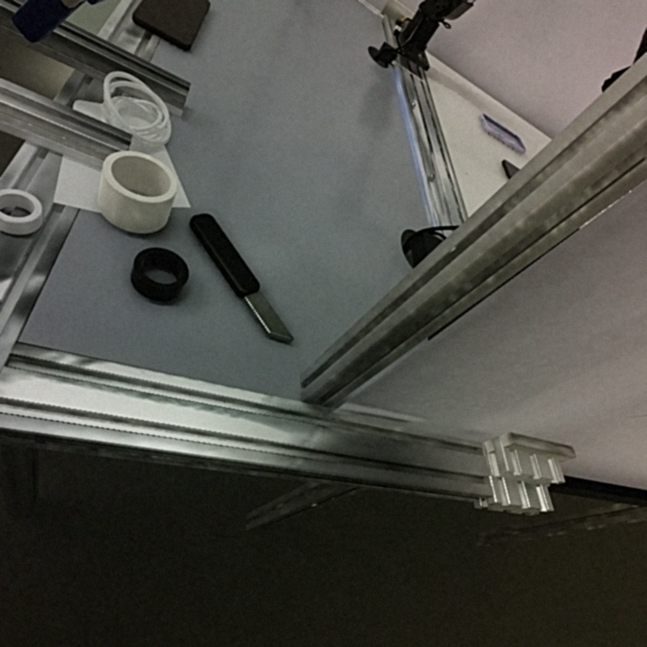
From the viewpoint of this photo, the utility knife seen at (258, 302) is 15.5 inches away.
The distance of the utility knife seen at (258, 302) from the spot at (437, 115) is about 31.4 inches.
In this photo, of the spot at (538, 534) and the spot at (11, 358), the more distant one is the spot at (538, 534).
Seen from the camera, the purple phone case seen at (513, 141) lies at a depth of 45.1 inches.
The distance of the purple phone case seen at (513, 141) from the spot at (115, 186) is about 44.3 inches.
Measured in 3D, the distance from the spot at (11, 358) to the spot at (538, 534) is 52.6 inches.
